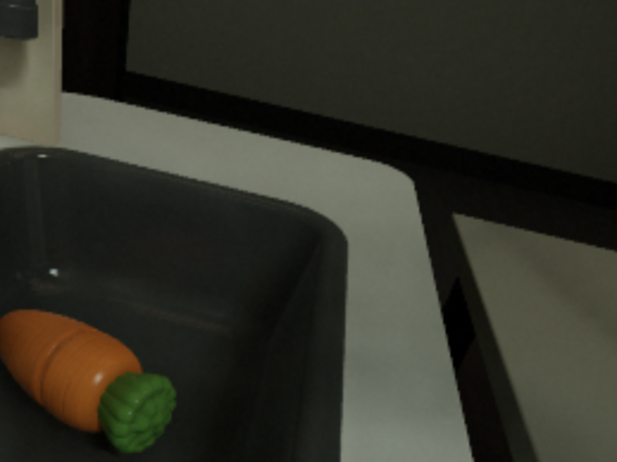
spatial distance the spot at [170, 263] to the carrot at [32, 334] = 9.7 cm.
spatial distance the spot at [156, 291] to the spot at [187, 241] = 3.2 cm.
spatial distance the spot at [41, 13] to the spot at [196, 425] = 20.6 cm.
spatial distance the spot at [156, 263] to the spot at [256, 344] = 6.8 cm.
